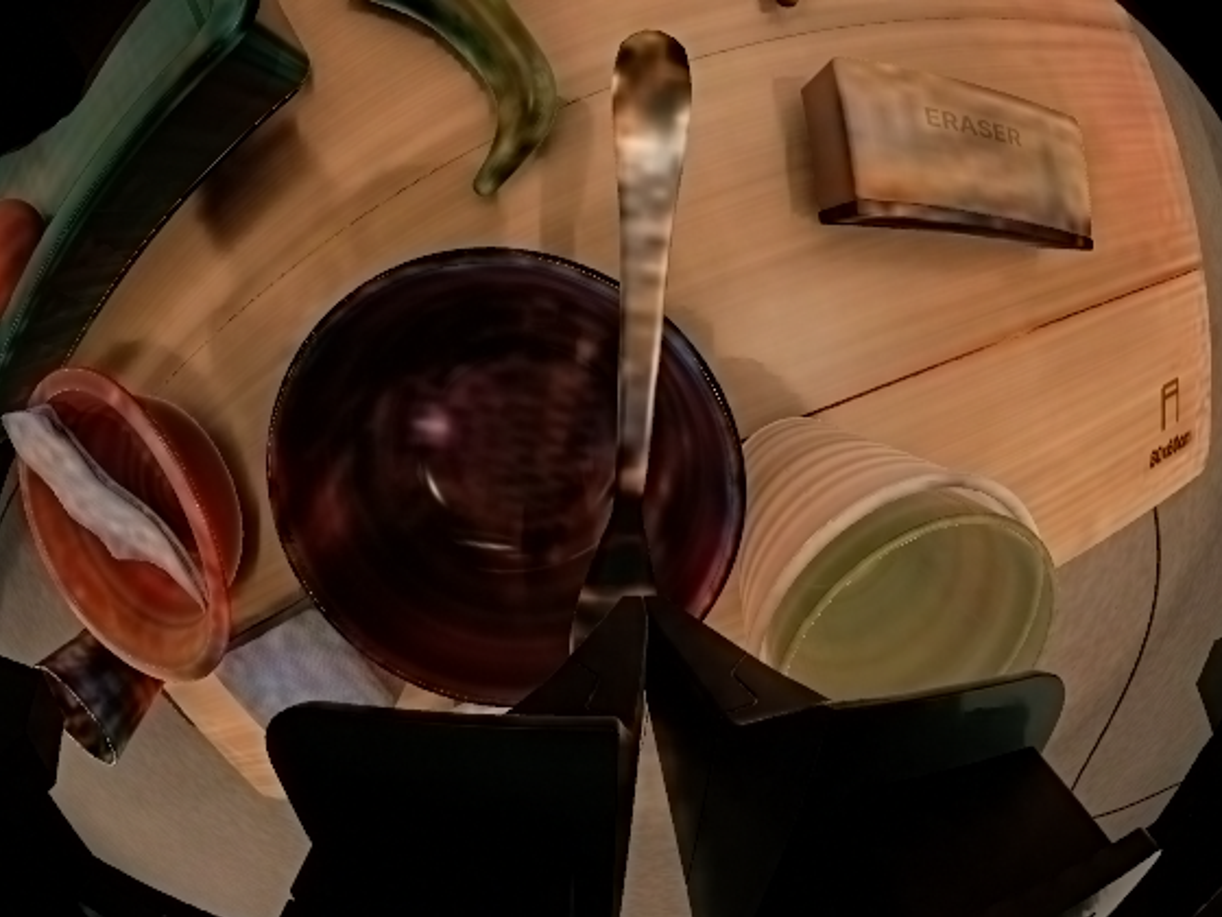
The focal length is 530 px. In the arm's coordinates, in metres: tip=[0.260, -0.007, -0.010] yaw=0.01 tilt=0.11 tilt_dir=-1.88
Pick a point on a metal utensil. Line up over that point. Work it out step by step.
Metal utensil: at (660, 62)
Spot straight below the gripper: (635, 544)
Gap right in the picture ≈ 0.007 m
Gap up in the picture ≈ 0.125 m
Picture right, in the arm's axes = (cos(yaw), sin(yaw)) = (cos(0.01), sin(0.01)) = (1.000, 0.010)
Picture up, in the arm's axes = (-sin(yaw), cos(yaw)) = (-0.010, 1.000)
Move = gap right × picture right + gap up × picture up = 0.007 × (1.000, 0.010) + 0.125 × (-0.010, 1.000) = (0.006, 0.125) m
New position = tip + move = (0.260, -0.007) + (0.006, 0.125) = (0.266, 0.118) m
Distance to move = √(0.006² + 0.125²) = 0.125 m
Lined up before the move (within 0.02 m)? 0.125 ≥ 0.02, so no
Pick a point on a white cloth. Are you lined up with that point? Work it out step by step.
White cloth: at (118, 522)
Spot straight below the gripper: (635, 544)
Gap right in the picture ≈ -0.256 m
Gap up in the picture ≈ -0.014 m (measured parallel to the ground, though from here the point appears above the landing spot)
Picture right, in the arm's axes = (cos(yaw), sin(yaw)) = (cos(0.01), sin(0.01)) = (1.000, 0.010)
Picture up, in the arm's axes = (-sin(yaw), cos(yaw)) = (-0.010, 1.000)
Move = gap right × picture right + gap up × picture up = -0.256 × (1.000, 0.010) + (-0.014) × (-0.010, 1.000) = (-0.256, -0.017) m
New position = tip + move = (0.260, -0.007) + (-0.256, -0.017) = (0.004, -0.024) m
Distance to move = √((-0.256)² + (-0.017)²) = 0.257 m
Lined up (within 0.02 m)? 0.257 ≥ 0.02, so no
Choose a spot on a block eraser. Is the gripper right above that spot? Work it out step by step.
Block eraser: at (961, 180)
Spot straight below the gripper: (635, 544)
Gap right in the picture ≈ 0.117 m
Gap up in the picture ≈ 0.117 m
Picture right, in the arm's axes = (cos(yaw), sin(yaw)) = (cos(0.01), sin(0.01)) = (1.000, 0.010)
Picture up, in the arm's axes = (-sin(yaw), cos(yaw)) = (-0.010, 1.000)
Move = gap right × picture right + gap up × picture up = 0.117 × (1.000, 0.010) + 0.117 × (-0.010, 1.000) = (0.116, 0.118) m
New position = tip + move = (0.260, -0.007) + (0.116, 0.118) = (0.376, 0.111) m
Distance to move = √(0.116² + 0.118²) = 0.165 m
Lined up (within 0.02 m)? 0.165 ≥ 0.02, so no
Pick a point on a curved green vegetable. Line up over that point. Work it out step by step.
Curved green vegetable: at (509, 40)
Spot straight below the gripper: (635, 544)
Gap right in the picture ≈ -0.037 m
Gap up in the picture ≈ 0.159 m
Picture right, in the arm's axes = (cos(yaw), sin(yaw)) = (cos(0.01), sin(0.01)) = (1.000, 0.010)
Picture up, in the arm's axes = (-sin(yaw), cos(yaw)) = (-0.010, 1.000)
Move = gap right × picture right + gap up × picture up = -0.037 × (1.000, 0.010) + 0.159 × (-0.010, 1.000) = (-0.039, 0.159) m
New position = tip + move = (0.260, -0.007) + (-0.039, 0.159) = (0.221, 0.152) m
Distance to move = √((-0.039)² + 0.159²) = 0.164 m
Lined up before the move (within 0.02 m)? 0.164 ≥ 0.02, so no
